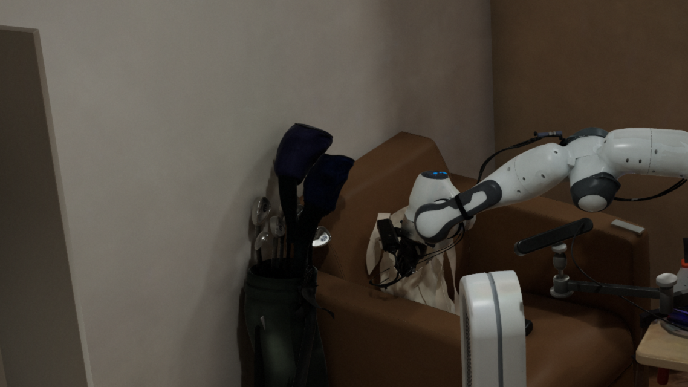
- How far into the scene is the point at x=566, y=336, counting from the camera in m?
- roughly 4.69 meters
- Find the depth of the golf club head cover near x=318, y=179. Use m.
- roughly 4.41 meters
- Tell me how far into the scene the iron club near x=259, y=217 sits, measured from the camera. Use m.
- roughly 4.51 meters
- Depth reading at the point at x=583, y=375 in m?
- roughly 4.63 meters
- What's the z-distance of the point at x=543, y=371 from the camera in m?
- roughly 4.55 meters
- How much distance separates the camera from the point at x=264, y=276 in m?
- roughly 4.53 meters
